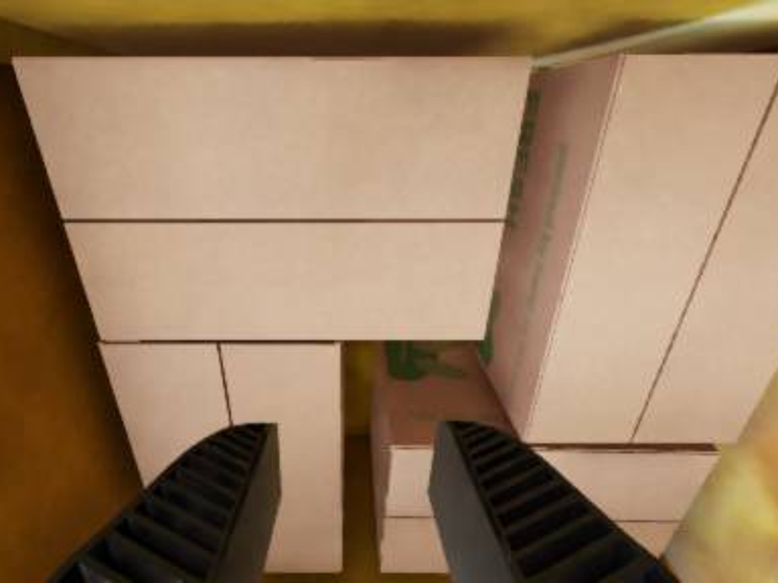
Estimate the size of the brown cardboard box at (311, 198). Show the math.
Actual size ≈ 17.5 cm
Edge pixels: (55, 198), (508, 198)
Apparent size = 508 - 55 = 453 px
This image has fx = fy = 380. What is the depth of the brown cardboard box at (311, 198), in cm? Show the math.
Depth = focal length · actual size / apparent size = 380 · 17.5 / 453 = 14.7 cm
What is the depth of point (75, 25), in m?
0.14
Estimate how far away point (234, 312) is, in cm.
16.9
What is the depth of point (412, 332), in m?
0.17
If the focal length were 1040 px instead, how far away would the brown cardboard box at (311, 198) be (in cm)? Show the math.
Depth = focal length · actual size / apparent size = 1040 · 17.5 / 453 = 40.2 cm
